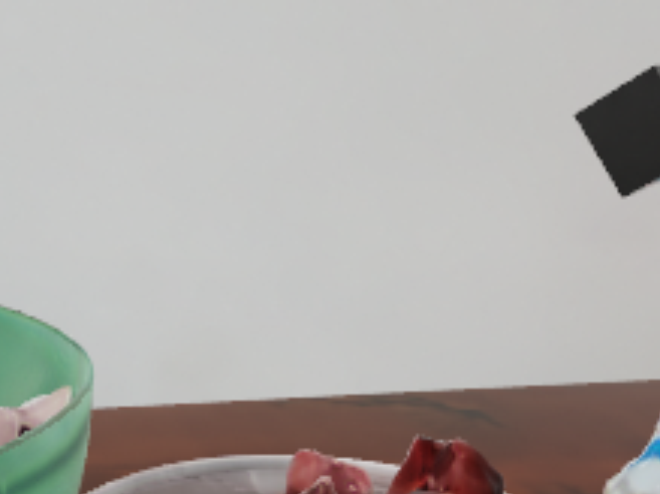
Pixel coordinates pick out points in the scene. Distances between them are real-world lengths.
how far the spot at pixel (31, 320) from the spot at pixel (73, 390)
4.7 centimetres
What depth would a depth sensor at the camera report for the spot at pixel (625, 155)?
28.4 centimetres
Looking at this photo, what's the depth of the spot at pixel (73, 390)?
40.5 centimetres
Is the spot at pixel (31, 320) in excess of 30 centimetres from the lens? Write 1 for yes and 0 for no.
1
